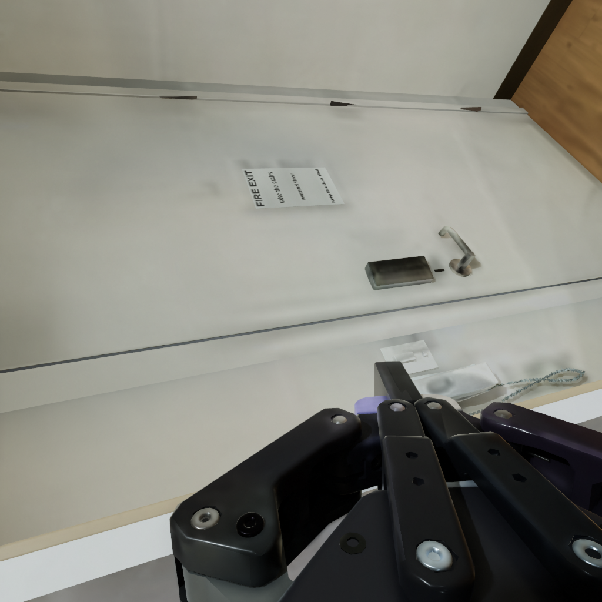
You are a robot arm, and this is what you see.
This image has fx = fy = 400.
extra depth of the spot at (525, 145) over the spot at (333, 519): 1.5 m.
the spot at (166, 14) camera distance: 1.2 m.
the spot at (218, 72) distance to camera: 1.4 m.
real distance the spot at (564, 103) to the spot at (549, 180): 0.4 m.
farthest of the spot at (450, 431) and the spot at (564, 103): The spot at (564, 103).
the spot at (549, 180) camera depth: 1.5 m.
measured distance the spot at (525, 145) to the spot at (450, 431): 1.8 m.
